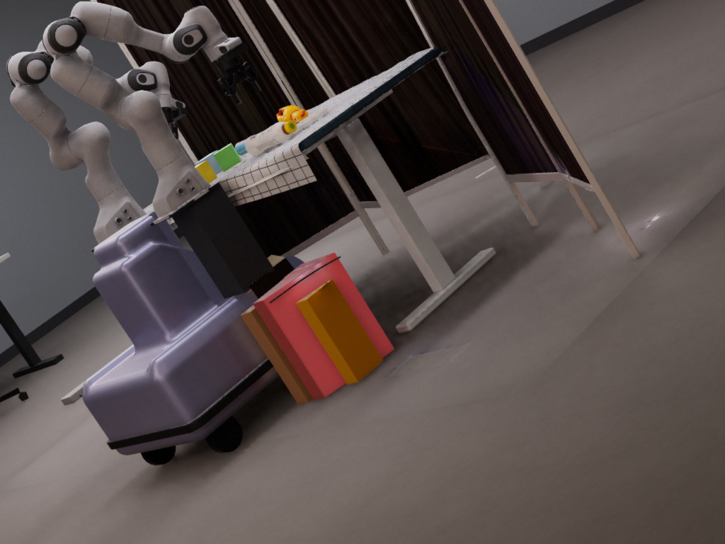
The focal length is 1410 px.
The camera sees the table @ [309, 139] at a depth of 4.31 m.
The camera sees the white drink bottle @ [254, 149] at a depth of 4.69 m.
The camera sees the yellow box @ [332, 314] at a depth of 4.38 m.
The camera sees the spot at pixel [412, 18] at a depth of 5.27 m.
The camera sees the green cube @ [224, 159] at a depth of 4.86 m.
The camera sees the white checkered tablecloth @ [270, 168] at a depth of 4.41 m.
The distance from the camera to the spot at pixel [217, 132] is 5.78 m.
